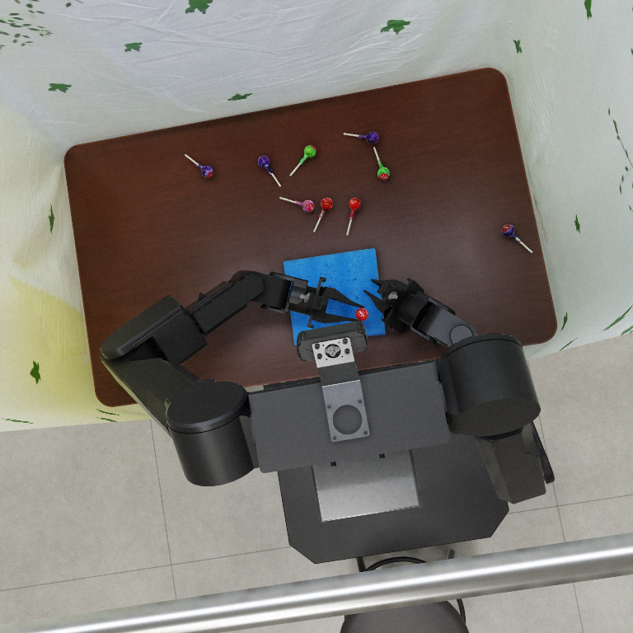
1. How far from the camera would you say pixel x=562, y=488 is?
about 2.15 m
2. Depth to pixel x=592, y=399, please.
about 2.16 m
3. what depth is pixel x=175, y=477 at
about 2.29 m
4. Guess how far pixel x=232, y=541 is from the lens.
about 2.25 m
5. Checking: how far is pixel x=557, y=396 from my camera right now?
about 2.17 m
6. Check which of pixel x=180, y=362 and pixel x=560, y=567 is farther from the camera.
pixel x=180, y=362
